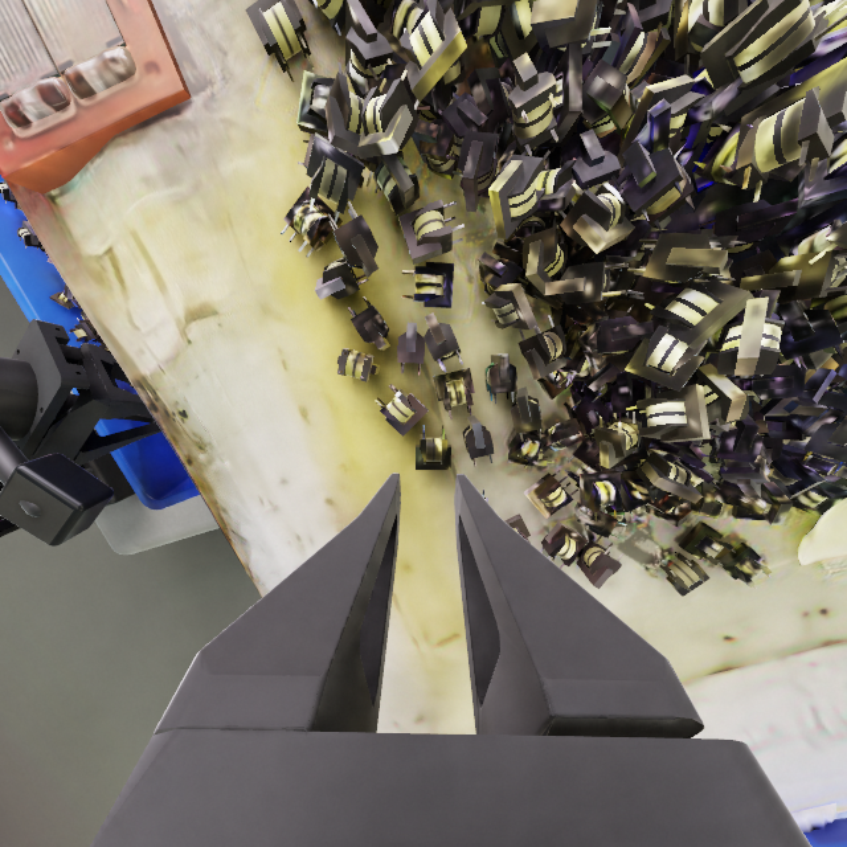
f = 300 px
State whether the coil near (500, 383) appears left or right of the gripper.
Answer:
Right
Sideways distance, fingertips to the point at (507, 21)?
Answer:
21 mm right
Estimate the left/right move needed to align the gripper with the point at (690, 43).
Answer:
62 mm right
